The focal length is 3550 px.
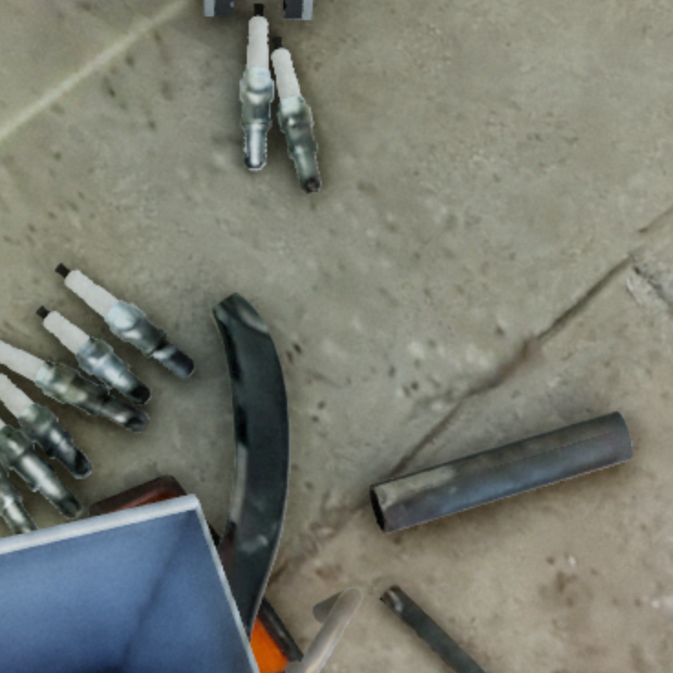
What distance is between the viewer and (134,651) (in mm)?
1513

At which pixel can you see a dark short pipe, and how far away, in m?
[401,511], 1.698 m

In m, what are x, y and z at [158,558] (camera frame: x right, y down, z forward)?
(-0.070, 0.088, 1.410)

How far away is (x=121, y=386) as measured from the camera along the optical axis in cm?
172.7

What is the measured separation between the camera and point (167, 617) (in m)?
1.441

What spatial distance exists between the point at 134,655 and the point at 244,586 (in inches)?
6.09

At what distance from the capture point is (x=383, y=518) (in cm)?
171.8

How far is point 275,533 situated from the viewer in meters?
1.675

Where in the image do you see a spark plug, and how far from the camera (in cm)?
(253, 92), 178.4 cm

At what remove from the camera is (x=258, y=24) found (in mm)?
1799

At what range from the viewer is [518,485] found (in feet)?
5.613

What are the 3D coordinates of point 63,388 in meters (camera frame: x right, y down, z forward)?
(-0.132, 0.025, 1.719)

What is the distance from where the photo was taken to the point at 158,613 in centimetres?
145.5

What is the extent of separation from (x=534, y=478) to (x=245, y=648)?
0.403 meters
